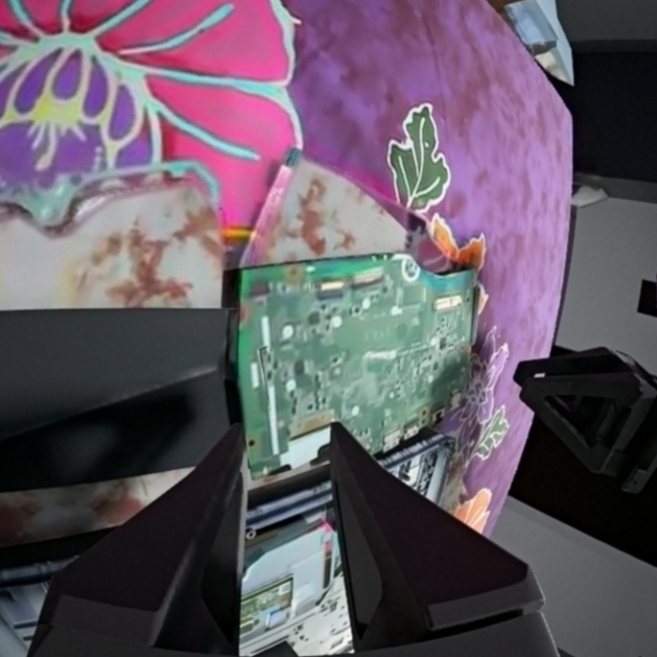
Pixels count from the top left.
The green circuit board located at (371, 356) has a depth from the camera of 7.2 inches.
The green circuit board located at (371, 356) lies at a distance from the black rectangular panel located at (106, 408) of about 4.8 inches.
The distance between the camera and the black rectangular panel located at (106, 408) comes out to 4.5 inches.
